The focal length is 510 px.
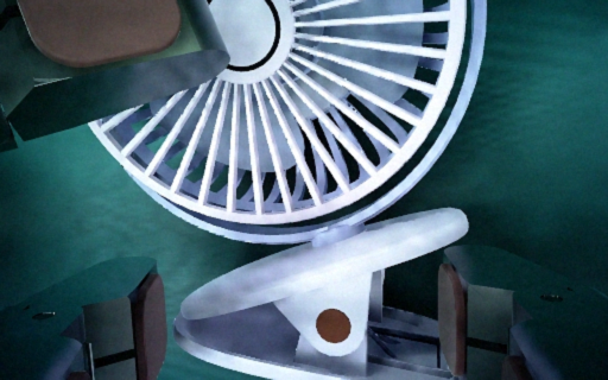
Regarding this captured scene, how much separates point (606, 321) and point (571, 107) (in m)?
0.127

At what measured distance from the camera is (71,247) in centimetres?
26.6

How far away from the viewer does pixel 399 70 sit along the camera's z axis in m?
0.186

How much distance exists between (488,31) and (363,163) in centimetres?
9.3

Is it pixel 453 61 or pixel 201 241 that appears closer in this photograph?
pixel 453 61

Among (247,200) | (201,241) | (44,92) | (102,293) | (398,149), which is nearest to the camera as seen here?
(44,92)

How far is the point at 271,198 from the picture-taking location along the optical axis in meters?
0.209

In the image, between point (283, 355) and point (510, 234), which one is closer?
point (283, 355)

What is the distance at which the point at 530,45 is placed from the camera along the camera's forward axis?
0.213m

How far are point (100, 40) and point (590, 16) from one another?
191 millimetres

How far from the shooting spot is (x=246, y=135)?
0.214m

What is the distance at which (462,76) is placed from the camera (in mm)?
219

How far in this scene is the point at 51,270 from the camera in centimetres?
27.0

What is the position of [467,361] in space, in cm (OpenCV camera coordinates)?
(4.5, 4.8, 14.3)

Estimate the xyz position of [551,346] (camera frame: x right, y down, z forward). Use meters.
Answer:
(0.047, 0.030, 0.097)

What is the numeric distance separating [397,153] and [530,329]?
7.8 cm

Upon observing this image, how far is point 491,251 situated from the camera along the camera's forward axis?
6.85 inches

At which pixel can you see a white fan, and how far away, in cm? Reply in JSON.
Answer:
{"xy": [331, 304], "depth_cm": 16.3}
